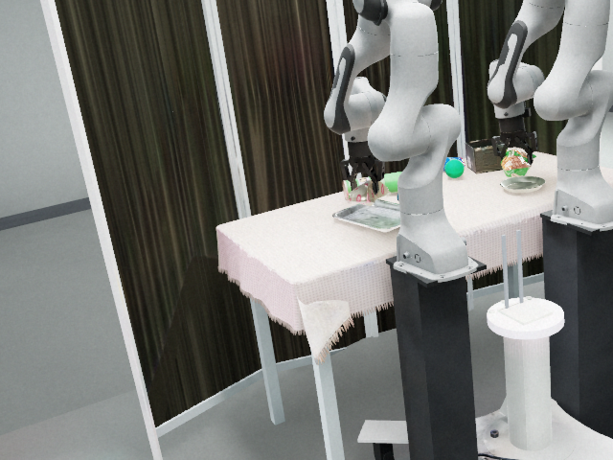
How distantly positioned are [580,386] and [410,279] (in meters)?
0.698

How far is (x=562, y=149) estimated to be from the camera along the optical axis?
200.6 centimetres

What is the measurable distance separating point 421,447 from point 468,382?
9.24 inches

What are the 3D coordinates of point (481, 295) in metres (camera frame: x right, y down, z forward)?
(0.757, 0.284, 3.240)

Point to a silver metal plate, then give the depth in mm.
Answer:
(508, 185), 2420 mm

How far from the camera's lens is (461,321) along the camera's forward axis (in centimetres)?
193.4

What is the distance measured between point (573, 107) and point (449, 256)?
1.719 feet

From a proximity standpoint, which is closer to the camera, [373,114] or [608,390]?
[373,114]

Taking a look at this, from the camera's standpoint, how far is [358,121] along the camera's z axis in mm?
2033

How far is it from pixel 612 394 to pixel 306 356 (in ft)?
3.848

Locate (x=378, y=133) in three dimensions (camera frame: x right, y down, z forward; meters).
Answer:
(0.168, -0.223, 1.741)

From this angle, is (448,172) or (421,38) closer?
(421,38)

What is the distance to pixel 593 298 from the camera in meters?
2.102

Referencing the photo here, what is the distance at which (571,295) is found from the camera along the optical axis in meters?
2.100

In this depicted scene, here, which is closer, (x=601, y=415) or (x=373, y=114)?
(x=373, y=114)

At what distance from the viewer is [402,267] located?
1.870 metres

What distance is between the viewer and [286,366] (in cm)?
291.5

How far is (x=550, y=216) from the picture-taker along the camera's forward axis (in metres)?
2.083
